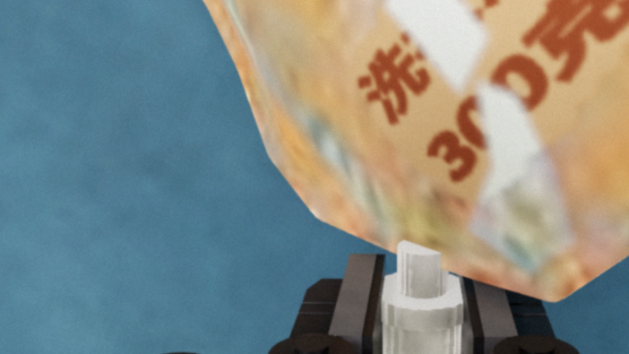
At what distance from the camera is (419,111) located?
12.9 cm

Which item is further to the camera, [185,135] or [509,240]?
[185,135]

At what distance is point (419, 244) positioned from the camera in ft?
0.481

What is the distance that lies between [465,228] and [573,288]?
0.021 metres

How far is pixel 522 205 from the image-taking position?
124 millimetres

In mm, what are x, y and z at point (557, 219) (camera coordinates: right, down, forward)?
(36, 6, 121)

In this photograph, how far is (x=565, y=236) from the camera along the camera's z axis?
121mm

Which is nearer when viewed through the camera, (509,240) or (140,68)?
(509,240)

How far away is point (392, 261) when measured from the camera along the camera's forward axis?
0.228 meters

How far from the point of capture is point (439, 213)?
138 mm

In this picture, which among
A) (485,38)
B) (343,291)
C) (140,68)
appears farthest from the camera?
(140,68)

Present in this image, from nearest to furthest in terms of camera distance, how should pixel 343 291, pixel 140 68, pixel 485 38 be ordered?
pixel 485 38
pixel 343 291
pixel 140 68

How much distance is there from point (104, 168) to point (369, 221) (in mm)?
102

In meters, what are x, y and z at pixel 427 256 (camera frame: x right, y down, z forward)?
(0.019, 0.014, 0.142)

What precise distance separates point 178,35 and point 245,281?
0.069 metres

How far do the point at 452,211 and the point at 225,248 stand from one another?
10.9 centimetres

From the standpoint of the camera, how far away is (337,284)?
153mm

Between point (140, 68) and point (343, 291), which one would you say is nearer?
point (343, 291)

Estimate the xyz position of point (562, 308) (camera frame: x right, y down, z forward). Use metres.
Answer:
(0.067, 0.036, 0.224)

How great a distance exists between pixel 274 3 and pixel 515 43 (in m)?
0.046

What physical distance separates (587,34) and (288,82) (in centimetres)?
5.9

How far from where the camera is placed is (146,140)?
9.00 inches

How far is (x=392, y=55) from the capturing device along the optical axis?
0.128m
